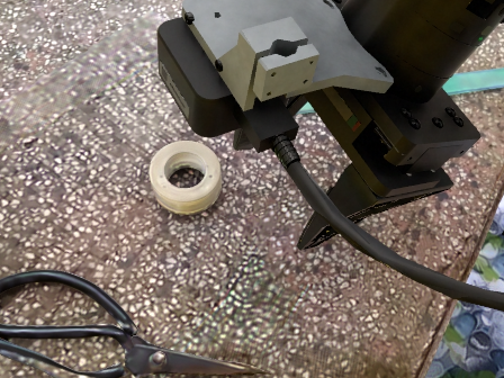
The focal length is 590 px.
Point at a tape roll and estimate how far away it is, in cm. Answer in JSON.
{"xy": [173, 198], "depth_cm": 34.0}
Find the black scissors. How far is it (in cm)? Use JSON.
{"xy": [146, 365], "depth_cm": 31.0}
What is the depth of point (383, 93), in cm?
24.7
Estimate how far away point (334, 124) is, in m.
0.252
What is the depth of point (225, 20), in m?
0.218
